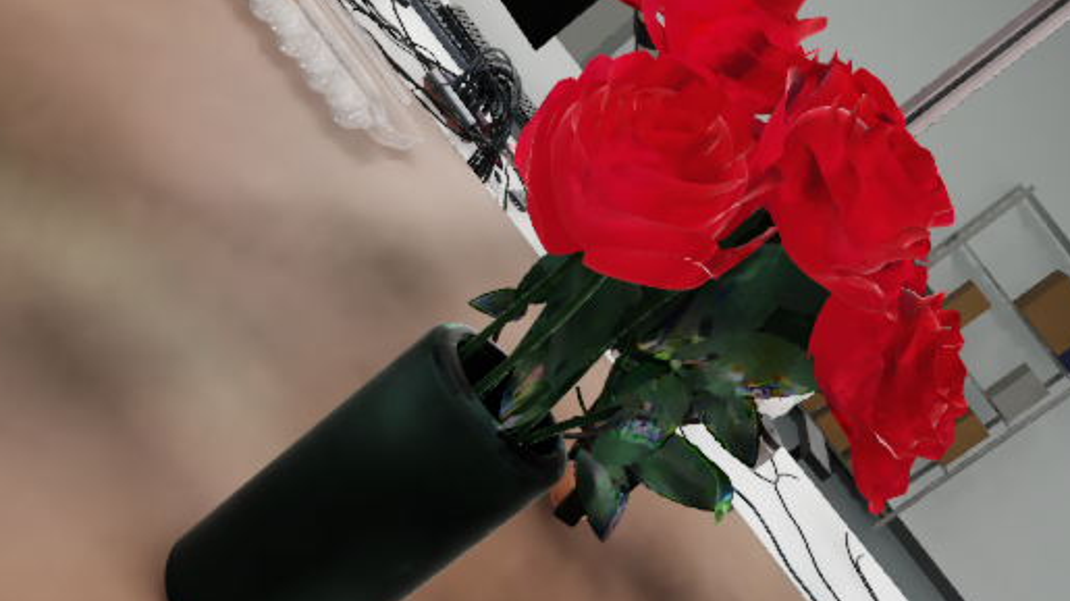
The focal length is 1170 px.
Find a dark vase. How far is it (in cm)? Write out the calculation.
Pixel: (397, 458)
Edge pixels: (301, 436), (417, 590)
Size in pixels = sqrt((417 - 301)**2 + (590 - 436)**2) = 193 px
Real size ~ 9.2 cm
Depth = focal length * real size / size in pixels = 1170 * 9.2 / 193 = 55.8 cm
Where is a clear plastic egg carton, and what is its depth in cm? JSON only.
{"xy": [308, 23], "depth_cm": 115.0}
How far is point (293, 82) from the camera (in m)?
1.186
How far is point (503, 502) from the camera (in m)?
0.535
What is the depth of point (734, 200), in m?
0.420
